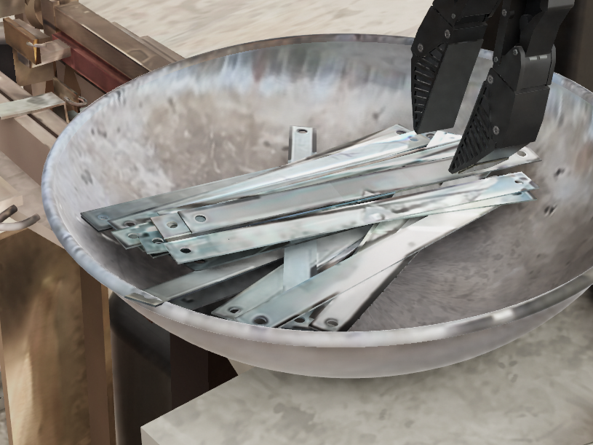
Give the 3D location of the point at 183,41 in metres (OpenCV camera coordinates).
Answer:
(-0.224, -0.359, 2.620)

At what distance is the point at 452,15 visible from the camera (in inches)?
28.64

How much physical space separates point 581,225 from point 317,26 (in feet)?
6.429

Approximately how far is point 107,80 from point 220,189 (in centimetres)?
31.6

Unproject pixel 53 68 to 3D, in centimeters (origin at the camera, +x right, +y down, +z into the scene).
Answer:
(-21.7, -13.7, 117.6)

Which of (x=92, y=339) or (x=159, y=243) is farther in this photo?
(x=92, y=339)

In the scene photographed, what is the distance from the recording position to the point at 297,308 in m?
0.665

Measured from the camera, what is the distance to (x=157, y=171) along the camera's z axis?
831mm

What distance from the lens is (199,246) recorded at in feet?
2.276

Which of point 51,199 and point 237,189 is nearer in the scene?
point 51,199

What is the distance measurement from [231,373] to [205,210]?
25.2 centimetres

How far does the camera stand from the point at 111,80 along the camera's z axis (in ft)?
3.423

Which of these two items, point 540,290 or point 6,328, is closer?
point 540,290

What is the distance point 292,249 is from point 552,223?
0.169 m

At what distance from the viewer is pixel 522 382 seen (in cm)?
71.1

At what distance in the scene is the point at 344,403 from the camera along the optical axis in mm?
696

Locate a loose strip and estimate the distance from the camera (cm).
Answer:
(424, 202), 75.8 cm

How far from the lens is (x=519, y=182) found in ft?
2.621
